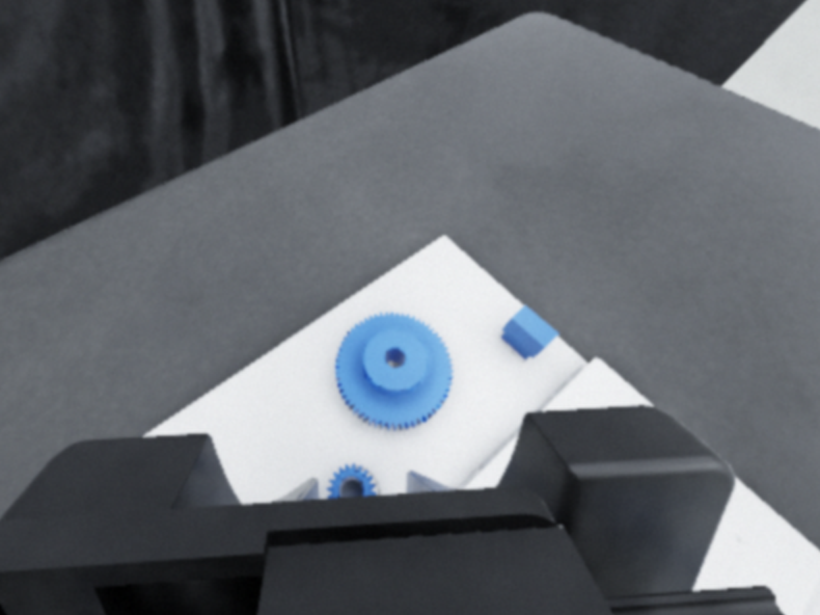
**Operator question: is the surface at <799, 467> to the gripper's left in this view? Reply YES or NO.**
NO.

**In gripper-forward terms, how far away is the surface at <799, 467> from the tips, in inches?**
~0.9 inches.

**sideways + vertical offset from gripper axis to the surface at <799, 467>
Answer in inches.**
8.6 inches to the right, 1.1 inches down.

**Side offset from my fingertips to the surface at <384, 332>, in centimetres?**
1.6 centimetres to the right.

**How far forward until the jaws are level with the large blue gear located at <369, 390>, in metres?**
~0.051 metres.

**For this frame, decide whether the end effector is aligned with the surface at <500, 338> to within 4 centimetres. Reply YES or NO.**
NO.

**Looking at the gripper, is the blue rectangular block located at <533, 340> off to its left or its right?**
Right.

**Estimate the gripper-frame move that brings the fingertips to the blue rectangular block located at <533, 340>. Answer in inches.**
3.5 inches to the right, 1.1 inches up, 2.2 inches forward.

